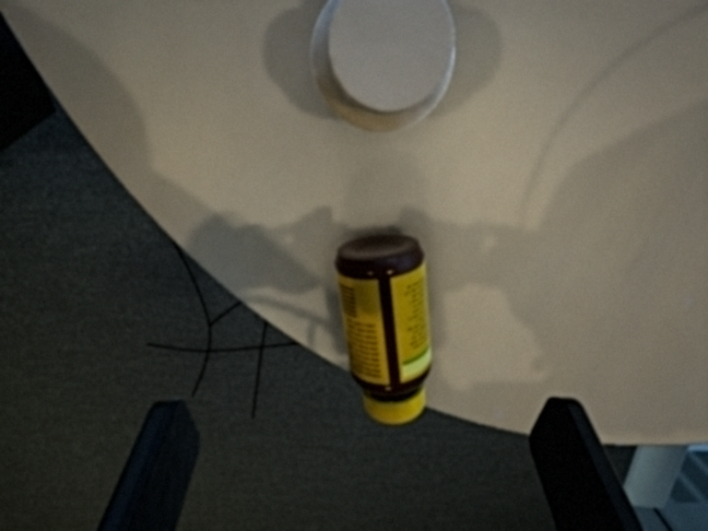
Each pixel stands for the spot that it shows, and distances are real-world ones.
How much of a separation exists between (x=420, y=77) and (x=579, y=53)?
0.138 metres

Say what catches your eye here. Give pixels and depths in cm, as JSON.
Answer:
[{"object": "yellow-capped bottle", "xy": [383, 308], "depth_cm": 20.8}]

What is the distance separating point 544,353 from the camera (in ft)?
0.909

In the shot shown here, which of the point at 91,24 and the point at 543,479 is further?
the point at 91,24

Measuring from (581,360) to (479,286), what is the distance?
9.5cm

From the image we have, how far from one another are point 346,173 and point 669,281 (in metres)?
0.218

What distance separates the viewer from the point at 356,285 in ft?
0.681

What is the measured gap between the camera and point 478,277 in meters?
0.256

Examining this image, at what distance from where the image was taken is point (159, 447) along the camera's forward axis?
0.274ft

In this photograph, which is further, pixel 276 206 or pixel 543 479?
pixel 276 206

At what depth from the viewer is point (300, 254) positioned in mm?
250

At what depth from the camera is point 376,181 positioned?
0.769ft

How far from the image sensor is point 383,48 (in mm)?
125

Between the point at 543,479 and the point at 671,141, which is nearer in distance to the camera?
the point at 543,479

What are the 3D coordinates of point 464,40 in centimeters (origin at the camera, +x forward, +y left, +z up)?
(21.0, -5.7, 11.7)

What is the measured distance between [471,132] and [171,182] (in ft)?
0.568

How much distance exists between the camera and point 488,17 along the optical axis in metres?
0.206

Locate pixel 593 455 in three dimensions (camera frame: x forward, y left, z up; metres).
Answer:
(0.081, -0.048, -0.038)
